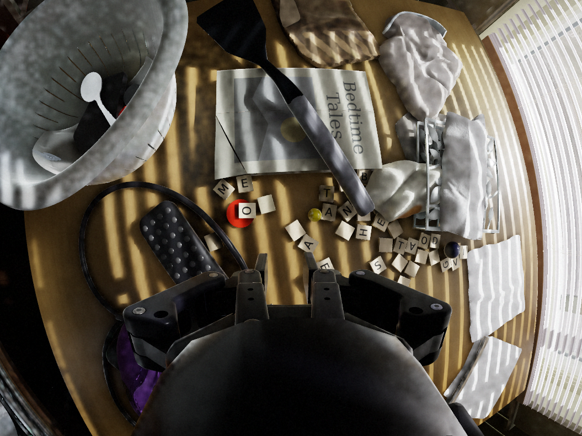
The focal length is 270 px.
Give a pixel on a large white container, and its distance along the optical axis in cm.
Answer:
(38, 59), 17.8 cm

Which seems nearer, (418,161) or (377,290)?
(377,290)

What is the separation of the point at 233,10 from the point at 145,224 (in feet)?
0.955

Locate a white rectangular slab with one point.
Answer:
(484, 390)

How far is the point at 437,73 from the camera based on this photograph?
0.333 metres

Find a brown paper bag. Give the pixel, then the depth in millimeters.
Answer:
(332, 25), 333 millimeters

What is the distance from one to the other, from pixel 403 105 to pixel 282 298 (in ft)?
1.054

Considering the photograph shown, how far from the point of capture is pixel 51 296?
27.3 cm

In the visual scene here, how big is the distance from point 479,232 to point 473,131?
5.35 inches

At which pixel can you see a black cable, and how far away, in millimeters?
(117, 187), 288 millimeters

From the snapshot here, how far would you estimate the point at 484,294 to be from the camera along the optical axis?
351 millimetres

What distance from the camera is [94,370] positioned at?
277 mm

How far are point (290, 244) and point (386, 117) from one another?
0.733 feet

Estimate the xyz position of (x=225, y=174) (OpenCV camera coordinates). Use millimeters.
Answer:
(-74, -49, 293)

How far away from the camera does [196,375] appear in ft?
0.128

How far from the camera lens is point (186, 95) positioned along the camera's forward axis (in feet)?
1.022

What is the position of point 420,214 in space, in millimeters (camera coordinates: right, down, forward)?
(178, -4, 339)

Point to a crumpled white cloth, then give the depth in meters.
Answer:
(409, 54), 0.332 meters

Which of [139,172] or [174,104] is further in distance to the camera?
[139,172]

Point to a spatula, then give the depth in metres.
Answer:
[241, 17], 0.271 metres

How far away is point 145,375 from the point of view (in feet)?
0.777

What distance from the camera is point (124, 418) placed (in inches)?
10.96
